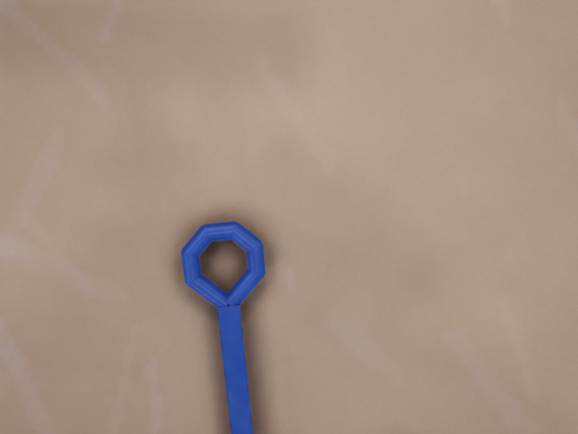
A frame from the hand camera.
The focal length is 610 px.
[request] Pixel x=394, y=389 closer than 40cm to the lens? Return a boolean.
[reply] True
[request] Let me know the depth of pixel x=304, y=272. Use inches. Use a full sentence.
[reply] From the viewpoint of this photo, pixel x=304, y=272 is 7.0in away.
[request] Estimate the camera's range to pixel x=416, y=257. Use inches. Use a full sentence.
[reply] Pixel x=416, y=257 appears at a camera distance of 7.2in.
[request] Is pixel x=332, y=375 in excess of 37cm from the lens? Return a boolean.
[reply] False
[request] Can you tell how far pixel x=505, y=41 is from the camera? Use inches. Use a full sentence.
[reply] The camera is separated from pixel x=505, y=41 by 6.7in.
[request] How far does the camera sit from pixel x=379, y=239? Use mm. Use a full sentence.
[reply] Along the camera's viewing axis, pixel x=379, y=239 is 179mm out.
